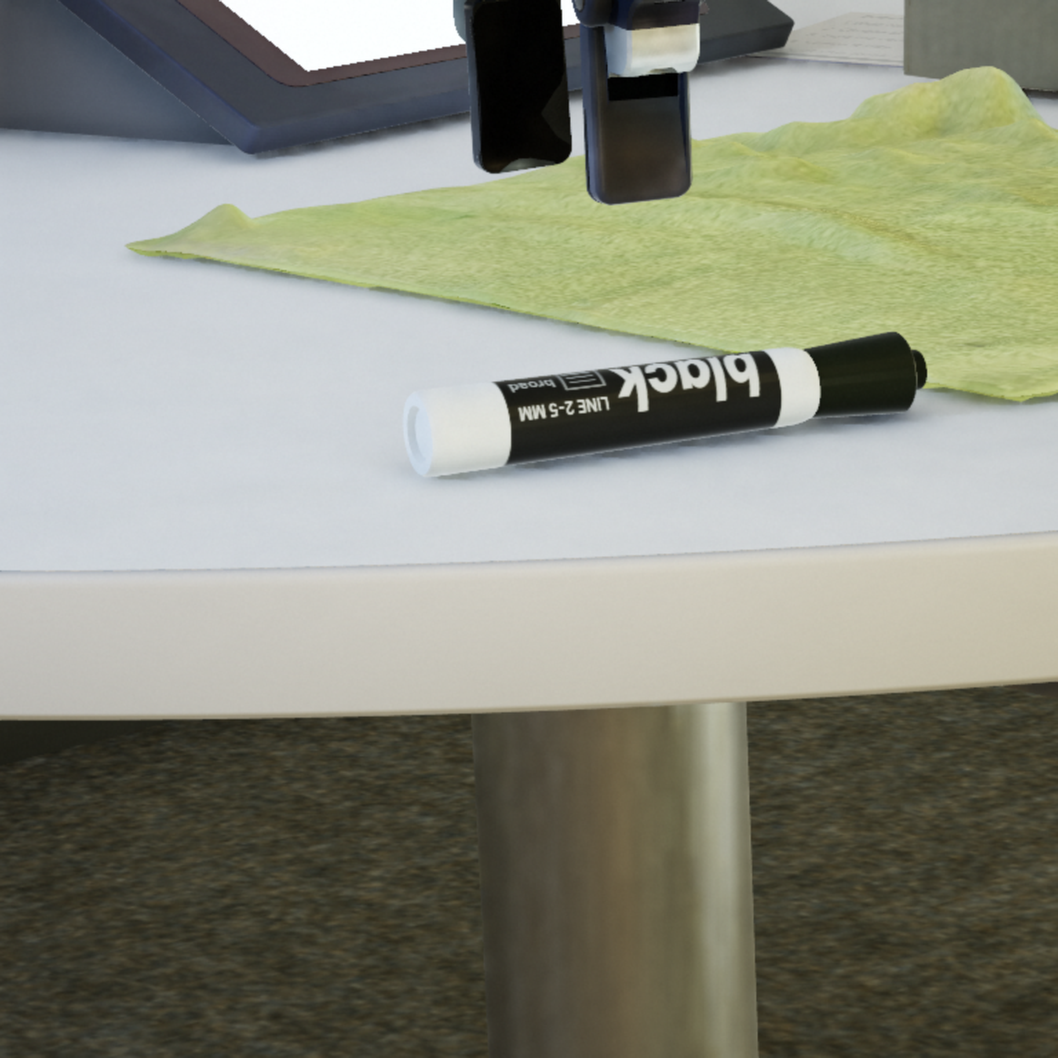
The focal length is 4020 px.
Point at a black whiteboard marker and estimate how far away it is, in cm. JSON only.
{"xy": [470, 440], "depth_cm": 84.5}
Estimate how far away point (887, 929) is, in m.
2.738
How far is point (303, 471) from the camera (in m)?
0.862
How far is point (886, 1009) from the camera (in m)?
2.585
